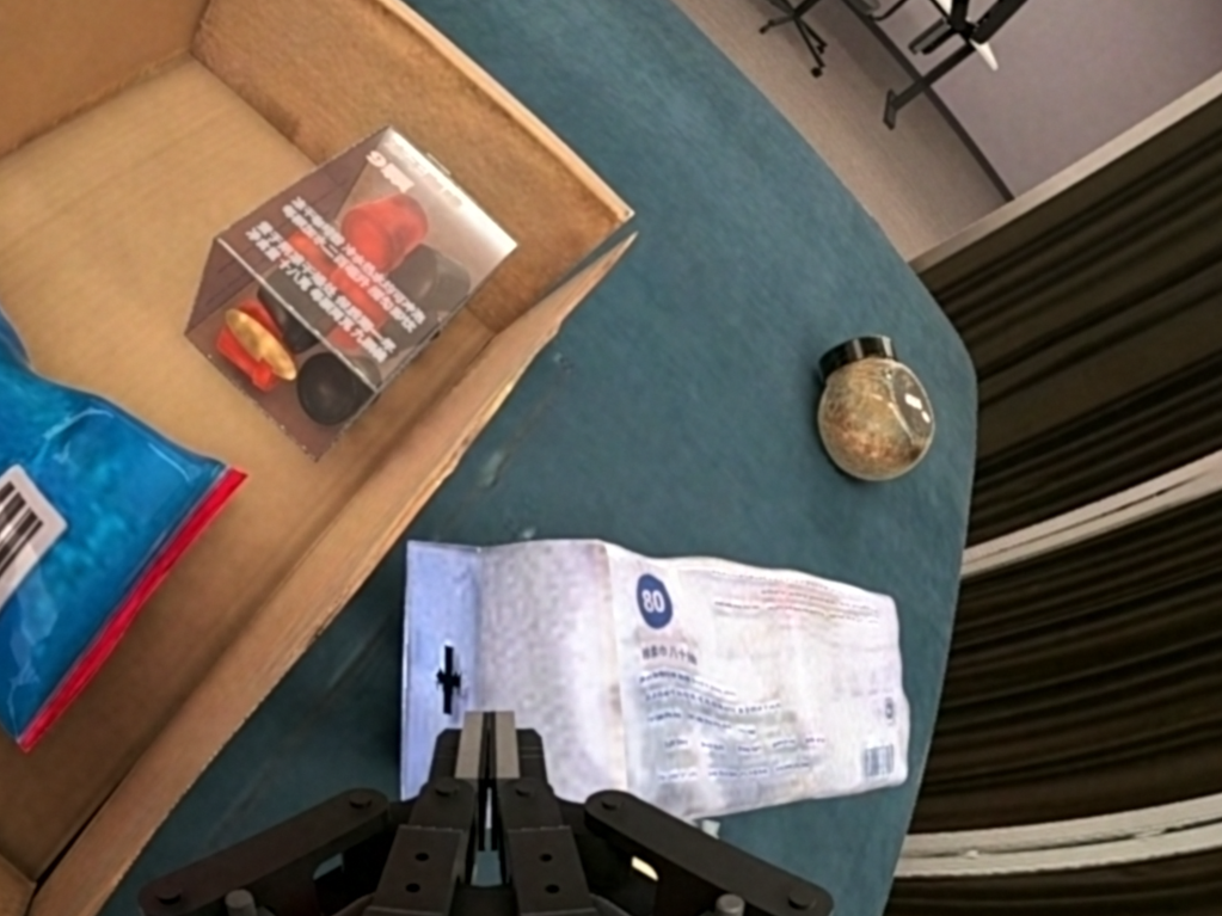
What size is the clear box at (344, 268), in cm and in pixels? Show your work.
True size ≈ 13.2 cm
Edge pixels: (233, 383), (443, 167)
Size in the image = √((443 − 233)² + (383 − 167)²) = 301 px
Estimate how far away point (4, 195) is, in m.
0.280
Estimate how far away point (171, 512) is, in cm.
23.1
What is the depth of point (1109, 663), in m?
0.630
